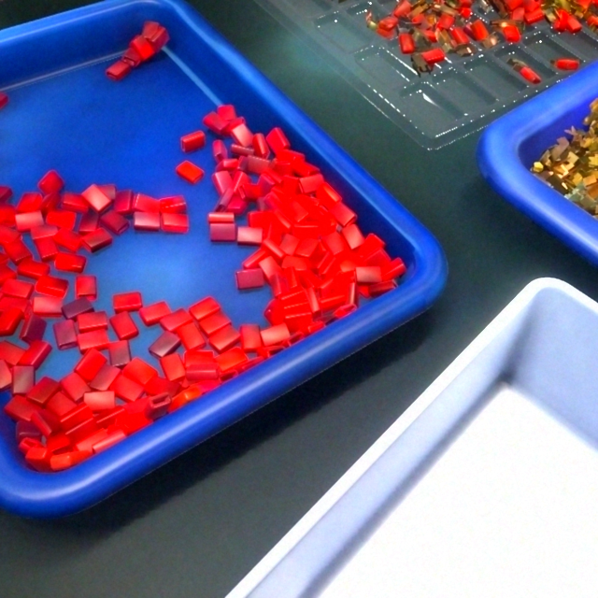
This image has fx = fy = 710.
Q1. The point at 573,585 — depth? Report lengths in cm.
A1. 24.0

Q2. Distance from the red sleeve @ 198,137 to the point at 4,424? Report lengths in cm.
A2. 16.3

Q3. Say the depth of the red sleeve @ 198,137. Report lengths in cm.
A3. 33.8

Q4. Distance from camera to the point at 4,424: does it exceed 10 cm? Answer yes or no.
A4. Yes.

